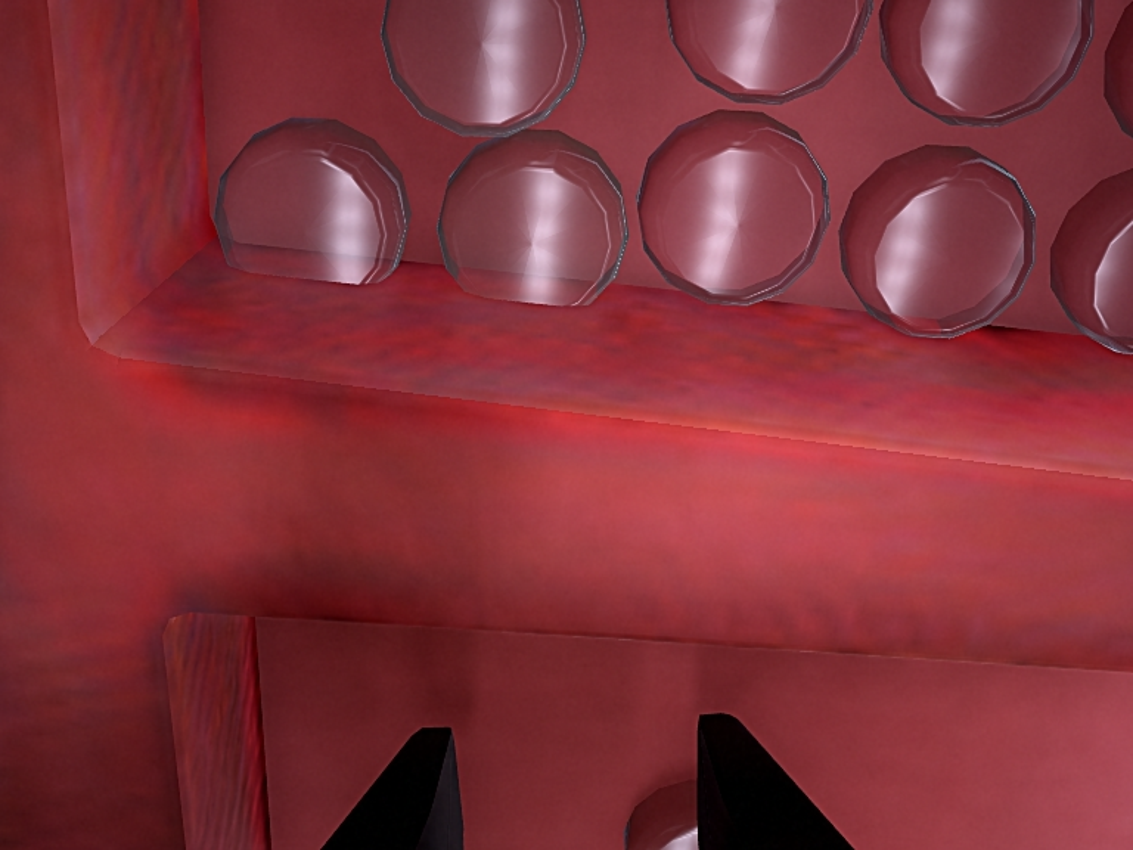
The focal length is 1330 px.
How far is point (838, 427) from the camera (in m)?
0.087
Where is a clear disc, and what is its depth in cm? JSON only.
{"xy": [536, 195], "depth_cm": 9.6}
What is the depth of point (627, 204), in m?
0.102
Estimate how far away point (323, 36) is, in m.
0.096
